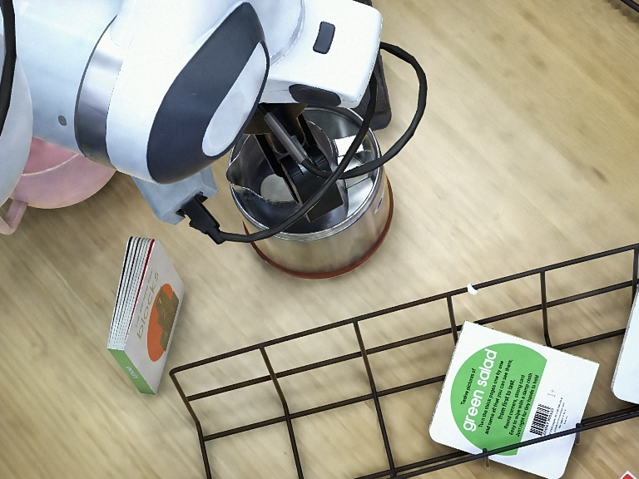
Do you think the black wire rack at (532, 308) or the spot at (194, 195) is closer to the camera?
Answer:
spot at (194, 195)
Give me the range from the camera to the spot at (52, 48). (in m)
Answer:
0.91
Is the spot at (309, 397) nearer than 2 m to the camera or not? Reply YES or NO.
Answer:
YES.
